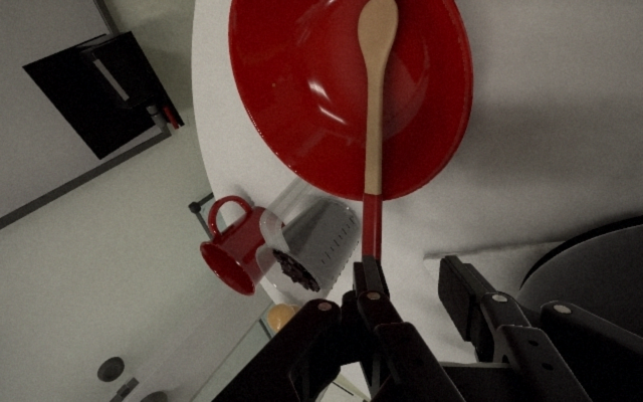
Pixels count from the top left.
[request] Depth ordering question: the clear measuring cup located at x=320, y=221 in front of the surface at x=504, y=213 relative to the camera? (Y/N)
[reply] N
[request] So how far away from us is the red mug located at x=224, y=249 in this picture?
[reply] It's about 36.4 cm away.
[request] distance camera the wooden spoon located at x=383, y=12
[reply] Around 18.7 cm.
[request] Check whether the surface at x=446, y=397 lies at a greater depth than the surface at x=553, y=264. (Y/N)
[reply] N
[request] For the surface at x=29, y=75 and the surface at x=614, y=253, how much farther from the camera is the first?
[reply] The gap is 41.6 cm.
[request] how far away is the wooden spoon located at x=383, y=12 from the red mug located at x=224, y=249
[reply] Somewhere around 28.4 cm.
